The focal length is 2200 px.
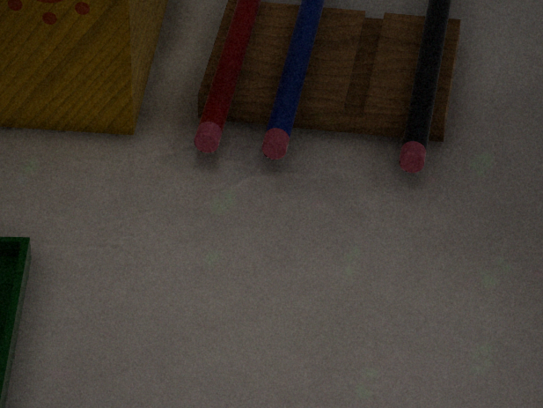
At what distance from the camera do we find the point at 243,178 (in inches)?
29.19

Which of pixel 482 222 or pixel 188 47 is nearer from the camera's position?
pixel 482 222

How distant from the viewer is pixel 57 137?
760 mm

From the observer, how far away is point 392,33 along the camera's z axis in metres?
0.794

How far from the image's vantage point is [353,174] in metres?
0.744

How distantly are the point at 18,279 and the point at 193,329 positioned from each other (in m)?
0.056

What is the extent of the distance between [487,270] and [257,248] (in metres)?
0.075

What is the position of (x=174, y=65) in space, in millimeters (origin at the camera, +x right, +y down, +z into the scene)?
(-35, -50, 796)

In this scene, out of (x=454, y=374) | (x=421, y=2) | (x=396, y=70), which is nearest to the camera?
(x=454, y=374)

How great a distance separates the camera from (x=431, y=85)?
2.486 ft

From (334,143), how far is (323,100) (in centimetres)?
1.6

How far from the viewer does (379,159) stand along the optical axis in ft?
2.462

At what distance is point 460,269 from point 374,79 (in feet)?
0.314

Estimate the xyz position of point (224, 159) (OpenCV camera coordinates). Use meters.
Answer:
(-0.016, -0.015, 0.750)

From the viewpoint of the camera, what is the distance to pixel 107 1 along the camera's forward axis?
28.64 inches

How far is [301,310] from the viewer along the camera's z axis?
2.254 feet

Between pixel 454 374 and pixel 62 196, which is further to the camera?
pixel 62 196

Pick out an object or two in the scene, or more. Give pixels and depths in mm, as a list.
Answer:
- blue pencil (297,48): 774 mm
- black pencil (436,3): 798 mm
- red pencil (234,56): 770 mm
